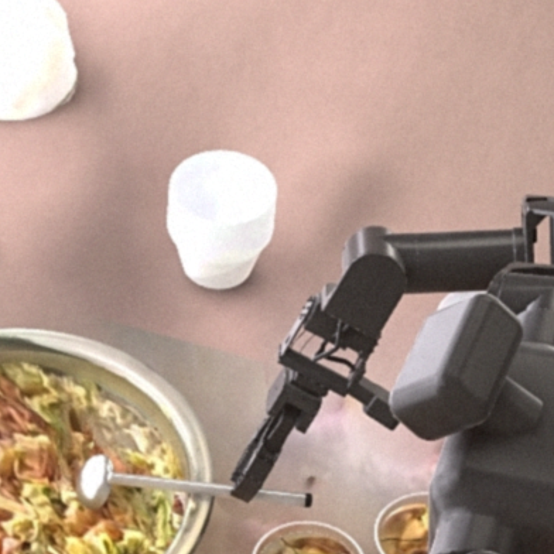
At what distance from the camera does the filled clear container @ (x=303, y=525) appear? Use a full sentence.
The camera is separated from the filled clear container @ (x=303, y=525) by 4.43 m.
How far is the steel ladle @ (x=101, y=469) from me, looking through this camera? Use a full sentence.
The steel ladle @ (x=101, y=469) appears at a camera distance of 4.36 m.
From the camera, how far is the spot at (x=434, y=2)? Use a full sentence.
From the lens, the spot at (x=434, y=2) is about 5.31 m away.
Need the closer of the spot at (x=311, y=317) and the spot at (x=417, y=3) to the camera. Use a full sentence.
Looking at the spot at (x=311, y=317) and the spot at (x=417, y=3), the camera sits closer to the spot at (x=311, y=317).
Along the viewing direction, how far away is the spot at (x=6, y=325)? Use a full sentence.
From the viewpoint of this photo, the spot at (x=6, y=325) is 4.77 m away.
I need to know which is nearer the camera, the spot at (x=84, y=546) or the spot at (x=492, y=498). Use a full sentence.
Between the spot at (x=84, y=546) and the spot at (x=492, y=498), the one more in the foreground is the spot at (x=492, y=498).
